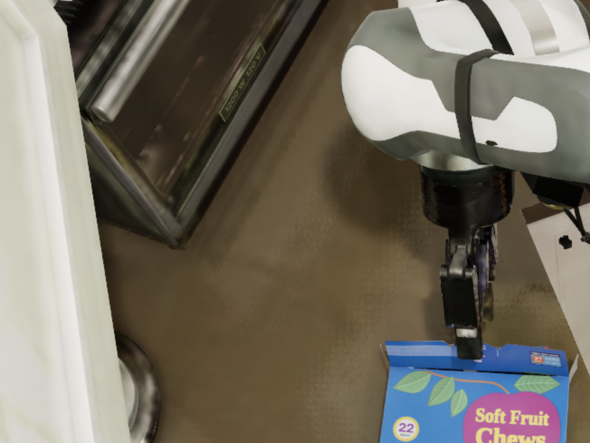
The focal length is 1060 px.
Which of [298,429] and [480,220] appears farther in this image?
[298,429]

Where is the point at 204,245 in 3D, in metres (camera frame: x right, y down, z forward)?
(-0.100, 0.026, 1.186)

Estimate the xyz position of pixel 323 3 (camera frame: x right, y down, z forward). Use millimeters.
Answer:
(35, -264, 1277)

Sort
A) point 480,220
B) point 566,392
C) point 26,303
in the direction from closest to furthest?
point 26,303, point 480,220, point 566,392

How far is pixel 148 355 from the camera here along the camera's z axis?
1.139 m

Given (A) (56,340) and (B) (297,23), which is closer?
(A) (56,340)

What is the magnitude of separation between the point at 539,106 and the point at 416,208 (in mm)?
581

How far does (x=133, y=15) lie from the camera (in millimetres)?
998

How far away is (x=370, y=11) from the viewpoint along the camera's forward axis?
1.280m

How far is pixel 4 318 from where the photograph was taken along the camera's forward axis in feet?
1.715

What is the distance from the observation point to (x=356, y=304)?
1104 millimetres

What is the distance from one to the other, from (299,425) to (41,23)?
51.1cm

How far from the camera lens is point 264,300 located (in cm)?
113.4

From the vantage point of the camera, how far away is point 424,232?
44.19 inches

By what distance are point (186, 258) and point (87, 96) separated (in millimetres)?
269

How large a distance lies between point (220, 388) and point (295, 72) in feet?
1.301

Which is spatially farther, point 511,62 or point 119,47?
point 119,47

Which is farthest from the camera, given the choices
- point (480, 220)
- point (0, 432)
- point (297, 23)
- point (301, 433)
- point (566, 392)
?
point (297, 23)

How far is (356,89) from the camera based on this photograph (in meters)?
0.696

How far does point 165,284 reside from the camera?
1.175 meters

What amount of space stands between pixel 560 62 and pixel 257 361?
618mm

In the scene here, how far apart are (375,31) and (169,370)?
1.819 ft

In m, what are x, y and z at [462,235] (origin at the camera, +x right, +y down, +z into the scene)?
(0.136, 0.012, 0.849)
